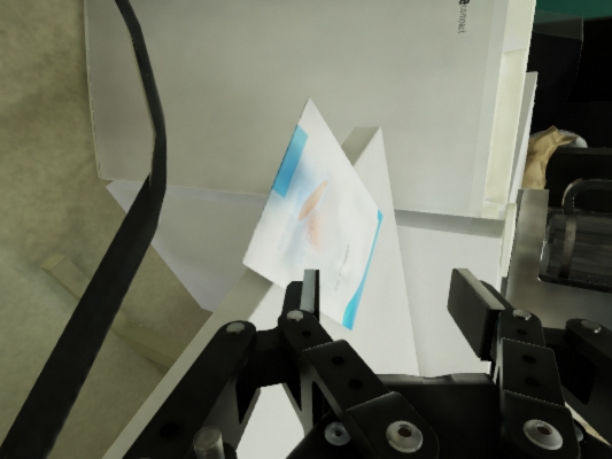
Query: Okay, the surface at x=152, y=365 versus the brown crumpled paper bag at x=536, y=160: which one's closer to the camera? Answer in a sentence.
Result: Of the surface at x=152, y=365 and the brown crumpled paper bag at x=536, y=160, nearest the camera position is the brown crumpled paper bag at x=536, y=160.
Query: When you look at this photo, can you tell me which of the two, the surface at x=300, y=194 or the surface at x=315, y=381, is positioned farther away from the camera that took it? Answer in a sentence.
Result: Of the surface at x=300, y=194 and the surface at x=315, y=381, the more remote from the camera is the surface at x=300, y=194.
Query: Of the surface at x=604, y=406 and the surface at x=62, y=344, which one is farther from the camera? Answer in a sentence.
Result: Comparing how far the surface at x=62, y=344 and the surface at x=604, y=406 are from the camera, the farther is the surface at x=604, y=406.
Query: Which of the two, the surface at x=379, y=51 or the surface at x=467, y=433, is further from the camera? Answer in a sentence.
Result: Seen from the camera, of the surface at x=379, y=51 and the surface at x=467, y=433 the further one is the surface at x=379, y=51.
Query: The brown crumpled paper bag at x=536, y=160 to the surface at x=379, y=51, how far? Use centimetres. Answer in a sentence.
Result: The brown crumpled paper bag at x=536, y=160 and the surface at x=379, y=51 sit about 55.2 cm from each other.
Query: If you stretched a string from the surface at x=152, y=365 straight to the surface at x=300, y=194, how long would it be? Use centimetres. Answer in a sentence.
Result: The distance of the surface at x=152, y=365 from the surface at x=300, y=194 is about 97.2 cm.
